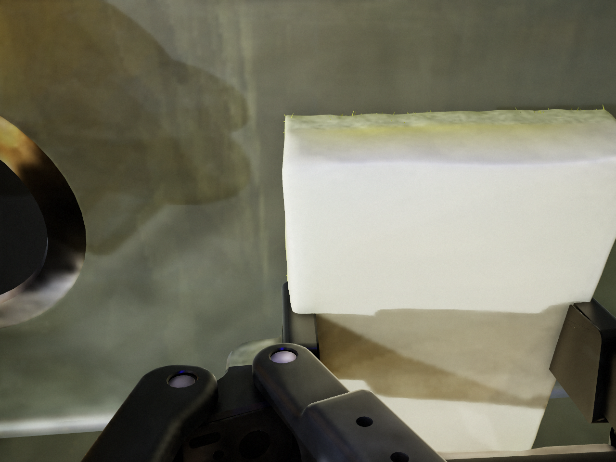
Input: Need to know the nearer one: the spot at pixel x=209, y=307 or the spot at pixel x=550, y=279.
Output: The spot at pixel x=550, y=279
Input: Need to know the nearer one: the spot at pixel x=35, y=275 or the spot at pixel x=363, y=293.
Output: The spot at pixel x=363, y=293
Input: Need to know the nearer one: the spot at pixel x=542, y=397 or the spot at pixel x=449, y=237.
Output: The spot at pixel x=449, y=237
